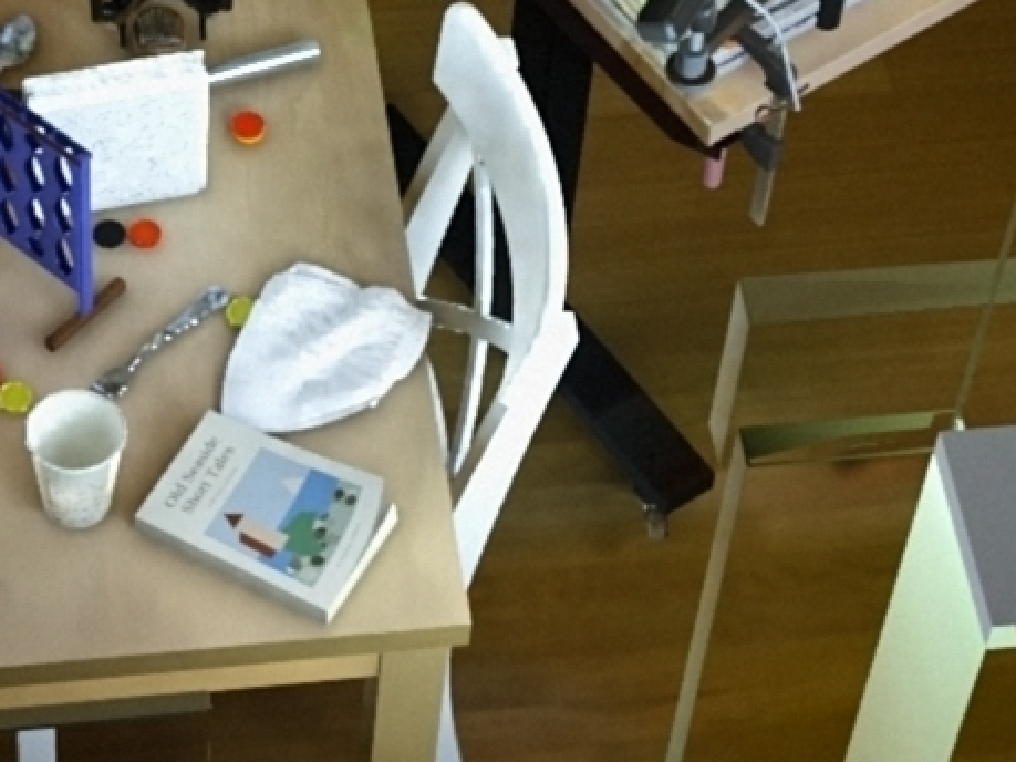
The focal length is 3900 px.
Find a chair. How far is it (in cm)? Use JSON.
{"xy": [492, 98], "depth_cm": 368.1}
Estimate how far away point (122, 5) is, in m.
3.799
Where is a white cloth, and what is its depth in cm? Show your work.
Position in the image: (317, 320)
Opposite edges: (239, 334), (396, 380)
Span in pixels = sqrt((396 - 239)**2 + (380 - 334)**2) = 164 px
Actual span ~ 15.9 cm
Distance from the camera = focal length * actual span / span in pixels = 3900 * 15.9 / 164 = 378.1 cm
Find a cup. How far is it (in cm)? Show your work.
Position in the image: (74, 421)
Opposite edges: (75, 390), (75, 527)
Span in pixels = 527 - 390 = 137 px
Actual span ~ 12.8 cm
Distance from the camera = focal length * actual span / span in pixels = 3900 * 12.8 / 137 = 364.4 cm
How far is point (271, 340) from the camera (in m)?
3.629
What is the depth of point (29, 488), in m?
3.526
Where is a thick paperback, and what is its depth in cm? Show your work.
Position in the image: (226, 470)
Opposite edges: (172, 462), (371, 560)
Span in pixels = sqrt((371 - 172)**2 + (560 - 462)**2) = 222 px
Actual span ~ 20.2 cm
Distance from the camera = focal length * actual span / span in pixels = 3900 * 20.2 / 222 = 354.9 cm
